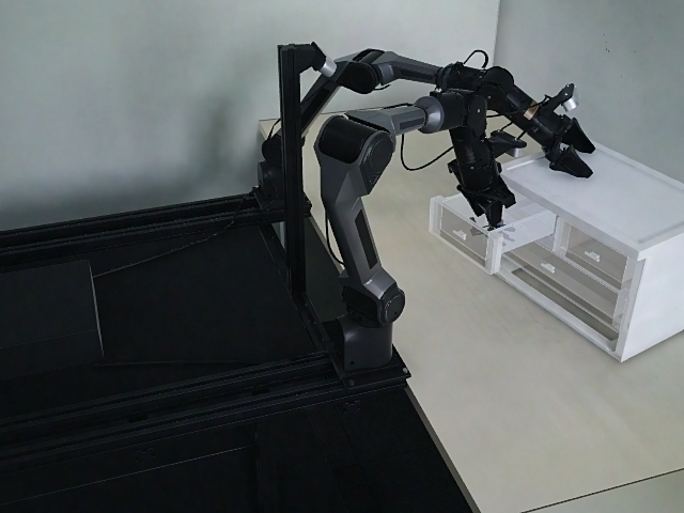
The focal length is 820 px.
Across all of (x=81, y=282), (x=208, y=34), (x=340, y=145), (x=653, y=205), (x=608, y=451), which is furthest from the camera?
(x=208, y=34)

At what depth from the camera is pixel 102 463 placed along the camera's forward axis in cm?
152.8

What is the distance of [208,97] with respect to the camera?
7.269 feet

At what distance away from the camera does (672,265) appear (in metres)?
1.372

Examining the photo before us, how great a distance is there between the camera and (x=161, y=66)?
2.136 metres

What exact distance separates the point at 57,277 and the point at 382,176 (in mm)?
825

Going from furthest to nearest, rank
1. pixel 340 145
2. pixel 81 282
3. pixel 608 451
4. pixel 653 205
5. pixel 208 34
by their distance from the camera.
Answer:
pixel 208 34 → pixel 81 282 → pixel 653 205 → pixel 608 451 → pixel 340 145

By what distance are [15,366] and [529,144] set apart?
1.387 m

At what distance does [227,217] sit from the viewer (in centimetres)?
180.8

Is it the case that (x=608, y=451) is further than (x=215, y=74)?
No

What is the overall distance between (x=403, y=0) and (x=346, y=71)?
71.7cm

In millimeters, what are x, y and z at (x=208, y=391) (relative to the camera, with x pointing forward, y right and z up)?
(1352, -219, -222)

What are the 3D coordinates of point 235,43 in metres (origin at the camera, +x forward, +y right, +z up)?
(2.153, -0.279, 0.559)

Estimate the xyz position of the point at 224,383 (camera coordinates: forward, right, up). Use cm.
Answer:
(135.6, -19.3, -20.9)

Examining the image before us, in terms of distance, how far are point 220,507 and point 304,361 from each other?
16.64 inches

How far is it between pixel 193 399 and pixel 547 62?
4.254ft

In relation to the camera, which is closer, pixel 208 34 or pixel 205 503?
pixel 205 503

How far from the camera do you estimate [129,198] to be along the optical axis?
2315 mm

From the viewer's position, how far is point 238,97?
7.343 ft

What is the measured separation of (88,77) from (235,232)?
0.653 metres

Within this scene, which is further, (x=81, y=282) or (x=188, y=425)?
(x=81, y=282)

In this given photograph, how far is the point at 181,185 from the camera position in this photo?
2.336 m

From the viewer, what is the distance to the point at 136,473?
4.957ft
